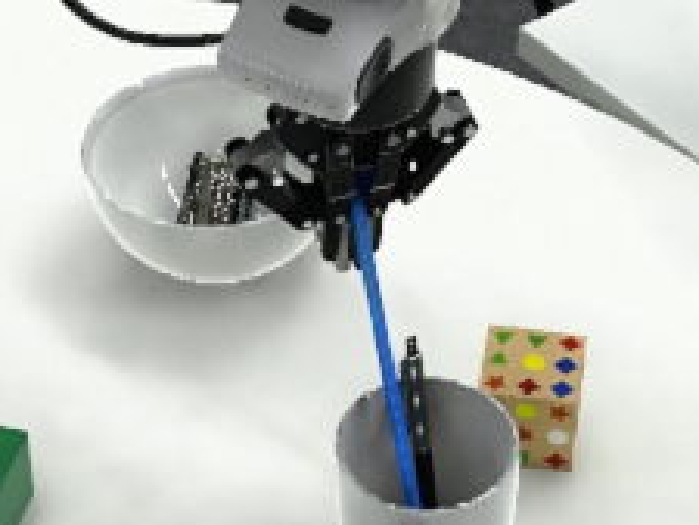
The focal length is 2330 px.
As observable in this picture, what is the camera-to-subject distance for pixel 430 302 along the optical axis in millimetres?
1368

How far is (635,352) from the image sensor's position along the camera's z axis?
4.392 feet

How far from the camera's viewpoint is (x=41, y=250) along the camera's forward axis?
1400 millimetres

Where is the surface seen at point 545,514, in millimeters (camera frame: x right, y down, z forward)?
(104, 134, 1246)

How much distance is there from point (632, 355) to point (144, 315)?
283 mm

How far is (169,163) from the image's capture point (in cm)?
142.2

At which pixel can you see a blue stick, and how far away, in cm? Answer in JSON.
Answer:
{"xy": [380, 318], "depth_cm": 115.8}

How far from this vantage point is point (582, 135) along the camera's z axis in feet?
4.88

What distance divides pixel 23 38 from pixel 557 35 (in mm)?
359

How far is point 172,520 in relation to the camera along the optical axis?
124.1cm

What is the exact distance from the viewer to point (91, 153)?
1.35m

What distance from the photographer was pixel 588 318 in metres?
1.36

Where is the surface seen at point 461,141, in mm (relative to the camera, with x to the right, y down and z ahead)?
(55, -60, 1147)
